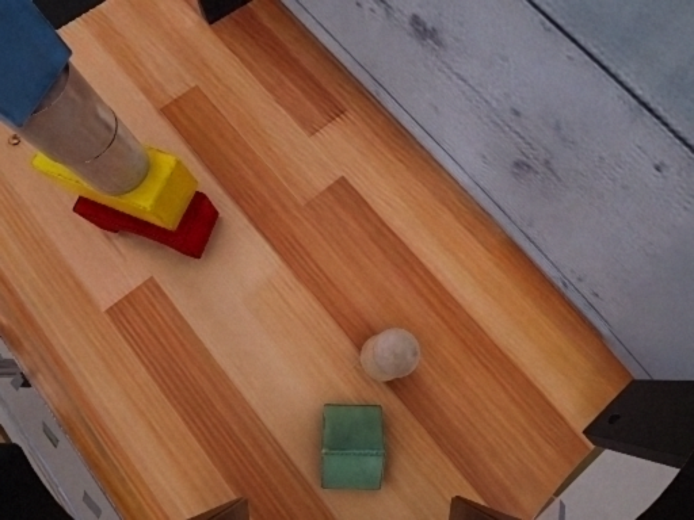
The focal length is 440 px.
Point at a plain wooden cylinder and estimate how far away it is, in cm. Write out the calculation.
Location: (118, 164)
Edges: (89, 186), (135, 137)
Size in the image = sqrt((135 - 89)^2 + (186 - 137)^2) = 67 px
Physical size ≈ 2.8 cm
Distance = focal length * physical size / size in the image = 440 * 2.8 / 67 = 18.4 cm
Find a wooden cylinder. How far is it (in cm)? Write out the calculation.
Location: (83, 126)
Edges: (36, 149), (98, 95)
Size in the image = sqrt((98 - 36)^2 + (149 - 95)^2) = 82 px
Physical size ≈ 2.8 cm
Distance = focal length * physical size / size in the image = 440 * 2.8 / 82 = 15.0 cm
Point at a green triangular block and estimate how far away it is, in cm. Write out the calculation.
Location: (350, 455)
Edges: (321, 446), (384, 448)
Size in the image = sqrt((384 - 321)^2 + (448 - 446)^2) = 63 px
Physical size ≈ 3.0 cm
Distance = focal length * physical size / size in the image = 440 * 3.0 / 63 = 21.0 cm
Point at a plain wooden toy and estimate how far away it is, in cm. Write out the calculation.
Location: (395, 354)
Edges: (379, 333), (401, 377)
Size in the image = sqrt((401 - 379)^2 + (377 - 333)^2) = 49 px
Physical size ≈ 1.9 cm
Distance = focal length * physical size / size in the image = 440 * 1.9 / 49 = 17.1 cm
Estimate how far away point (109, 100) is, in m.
0.270
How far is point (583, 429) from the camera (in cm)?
22.9
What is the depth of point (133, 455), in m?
0.220
